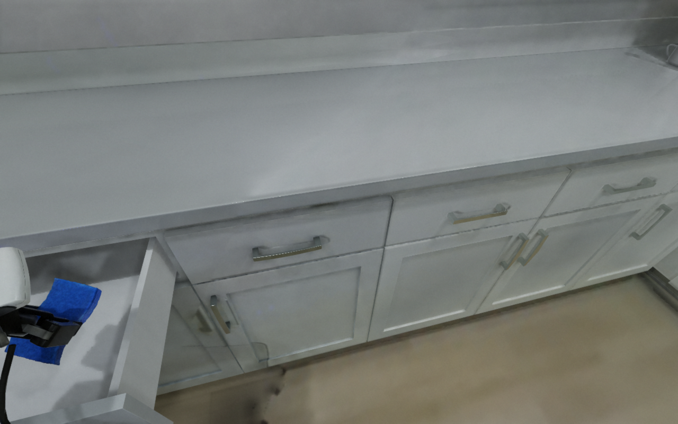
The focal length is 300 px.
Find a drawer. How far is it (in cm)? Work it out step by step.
Position in the image: (257, 248)
Endpoints: (176, 258), (387, 224)
Size in pixels = √((387 - 176)² + (258 - 224)²) = 214 px
True size ≈ 47.0 cm
Distance = focal length × true size / size in pixels = 300 × 47.0 / 214 = 65.9 cm
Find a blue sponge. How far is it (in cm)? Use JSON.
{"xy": [65, 296], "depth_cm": 46.5}
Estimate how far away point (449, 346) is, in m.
1.279
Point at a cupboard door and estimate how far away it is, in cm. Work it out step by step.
Position in the image: (293, 315)
Endpoints: (218, 328), (374, 298)
Size in pixels = √((374 - 218)² + (328 - 298)²) = 159 px
True size ≈ 46.2 cm
Distance = focal length × true size / size in pixels = 300 × 46.2 / 159 = 87.2 cm
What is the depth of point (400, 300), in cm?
102.7
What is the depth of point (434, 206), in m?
0.713
